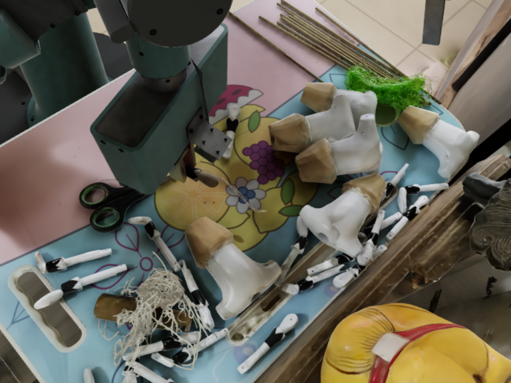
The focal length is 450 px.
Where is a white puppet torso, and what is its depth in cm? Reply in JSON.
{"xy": [233, 283], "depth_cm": 45.0}
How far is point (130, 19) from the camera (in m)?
0.210
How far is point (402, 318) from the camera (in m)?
0.408
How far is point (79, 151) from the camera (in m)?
0.537
